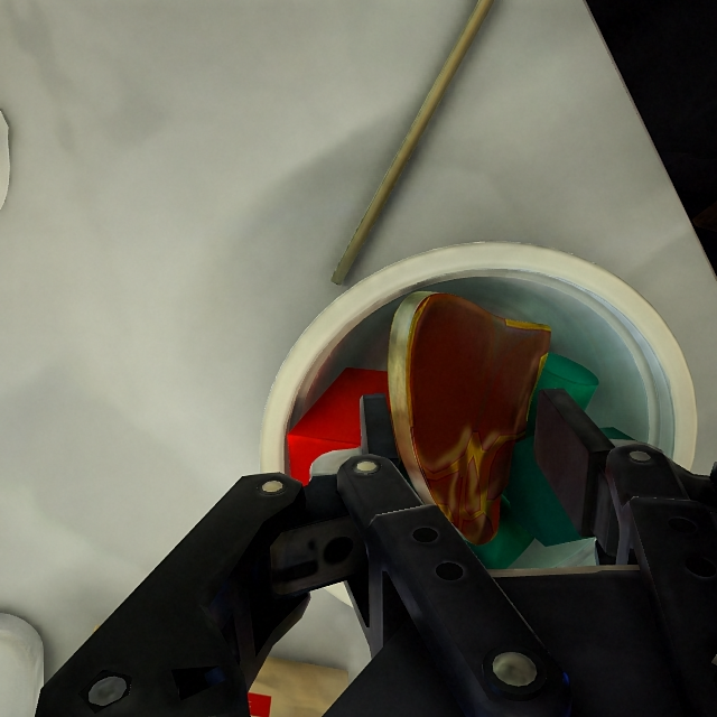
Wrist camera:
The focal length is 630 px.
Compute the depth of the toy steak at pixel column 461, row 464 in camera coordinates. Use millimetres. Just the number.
224
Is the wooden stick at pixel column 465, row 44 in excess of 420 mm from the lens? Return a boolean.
false
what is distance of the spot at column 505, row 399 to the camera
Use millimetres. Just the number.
232
